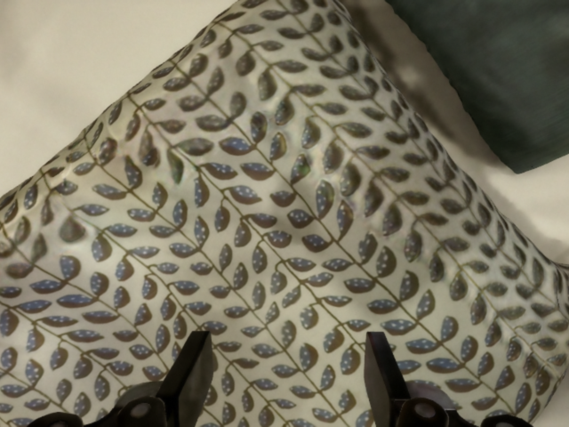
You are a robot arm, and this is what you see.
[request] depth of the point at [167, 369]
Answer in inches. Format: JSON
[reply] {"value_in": 11.1}
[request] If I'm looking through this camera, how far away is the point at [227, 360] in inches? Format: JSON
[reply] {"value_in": 10.7}
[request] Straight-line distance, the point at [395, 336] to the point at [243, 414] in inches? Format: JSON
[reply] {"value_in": 5.3}
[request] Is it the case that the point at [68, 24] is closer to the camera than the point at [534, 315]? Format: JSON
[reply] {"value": false}
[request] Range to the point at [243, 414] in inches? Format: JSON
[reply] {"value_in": 11.0}
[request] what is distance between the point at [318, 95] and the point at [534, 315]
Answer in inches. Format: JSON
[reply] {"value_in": 8.5}
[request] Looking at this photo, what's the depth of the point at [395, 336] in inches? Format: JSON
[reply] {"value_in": 9.4}
